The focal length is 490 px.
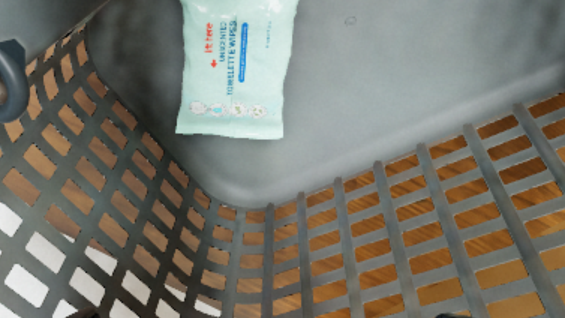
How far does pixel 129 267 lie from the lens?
32.8 cm

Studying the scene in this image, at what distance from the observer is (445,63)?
14.82 inches

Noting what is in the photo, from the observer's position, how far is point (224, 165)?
1.447ft

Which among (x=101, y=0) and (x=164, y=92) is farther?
(x=164, y=92)

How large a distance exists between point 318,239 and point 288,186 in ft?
0.366

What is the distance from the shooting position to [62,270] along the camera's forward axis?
0.279 metres

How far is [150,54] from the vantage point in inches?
14.66

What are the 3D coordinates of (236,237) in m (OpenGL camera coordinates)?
(-0.041, -0.068, -0.426)

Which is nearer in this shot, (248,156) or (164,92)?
(164,92)

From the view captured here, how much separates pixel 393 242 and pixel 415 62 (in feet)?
0.436

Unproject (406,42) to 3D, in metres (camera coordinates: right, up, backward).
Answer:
(0.089, 0.084, -0.366)

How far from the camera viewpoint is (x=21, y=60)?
10.5 cm

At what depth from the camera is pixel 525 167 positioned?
471mm

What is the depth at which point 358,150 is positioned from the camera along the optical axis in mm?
427

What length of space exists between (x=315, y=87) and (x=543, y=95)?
161 millimetres

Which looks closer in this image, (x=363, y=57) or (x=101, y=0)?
(x=101, y=0)

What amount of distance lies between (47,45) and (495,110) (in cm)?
35.6
